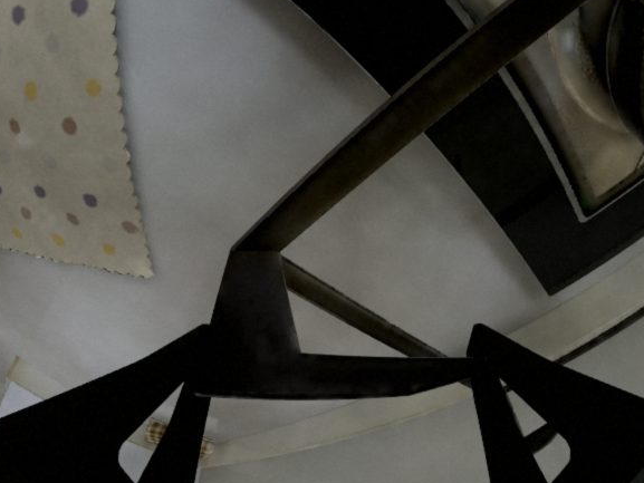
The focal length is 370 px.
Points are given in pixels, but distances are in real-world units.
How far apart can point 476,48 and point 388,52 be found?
0.282ft

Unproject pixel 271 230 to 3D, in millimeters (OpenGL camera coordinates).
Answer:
(-18, 4, -129)

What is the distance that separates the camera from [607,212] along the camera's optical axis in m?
0.212

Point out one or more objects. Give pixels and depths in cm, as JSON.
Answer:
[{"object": "black gas hob", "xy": [487, 135], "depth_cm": 18.5}, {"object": "black pan stand", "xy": [241, 336], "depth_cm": 10.8}]

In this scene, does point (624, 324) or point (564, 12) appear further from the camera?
point (624, 324)

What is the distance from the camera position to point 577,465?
5.0cm

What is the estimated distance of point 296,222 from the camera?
126mm

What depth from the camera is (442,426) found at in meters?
0.334

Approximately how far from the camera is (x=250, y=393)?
0.094 m

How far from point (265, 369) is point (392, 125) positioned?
0.258 feet

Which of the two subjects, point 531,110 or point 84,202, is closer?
point 531,110

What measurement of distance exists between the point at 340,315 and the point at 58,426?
0.126 metres

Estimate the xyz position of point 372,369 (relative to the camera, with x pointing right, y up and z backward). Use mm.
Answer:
(14, -36, -97)

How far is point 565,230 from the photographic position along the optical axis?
226 millimetres

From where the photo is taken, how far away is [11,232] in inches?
10.26

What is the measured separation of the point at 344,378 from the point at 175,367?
1.78 inches

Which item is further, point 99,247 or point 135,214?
point 99,247

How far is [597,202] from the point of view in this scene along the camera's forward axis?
0.663 feet
